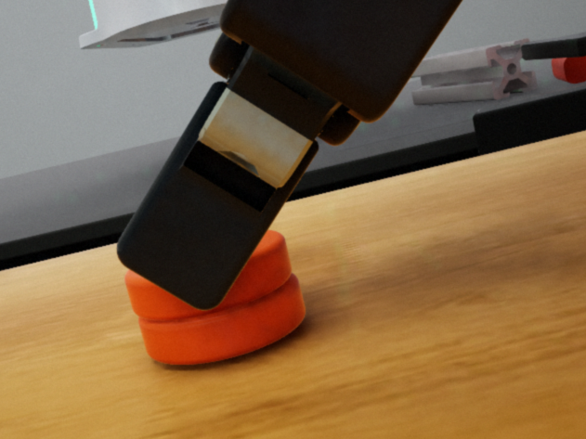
**Question:** Seen from the camera, which is farther off, the spot at pixel [543, 247] or the spot at pixel [325, 376]? Tell me briefly.
**Answer:** It would be the spot at pixel [543, 247].

**Question:** Seen from the camera, which is farther off, the spot at pixel [521, 203] or the spot at pixel [434, 362]? Tell me briefly.
**Answer:** It would be the spot at pixel [521, 203].

**Question:** Seen from the camera, which is farther off, the spot at pixel [576, 283] or the spot at pixel [462, 223]? Tell me briefly.
**Answer:** It would be the spot at pixel [462, 223].

**Question:** Using depth, how far is the spot at pixel [462, 223] from the spot at pixel [434, 362]? I need it in centimetres. Tell me briefly.
**Answer:** Straight line: 10.1 cm.

**Question:** Please report the distance between the lens and the spot at pixel [72, 315]. I need it in centimetres. Tell me briefly.
**Answer:** The camera is 23.5 cm from the spot at pixel [72, 315].

**Question:** I'd like to know the distance between the spot at pixel [521, 203] and the spot at pixel [576, 283]. I need it in centimetres. Tell me briefly.
**Answer:** About 8.2 cm.

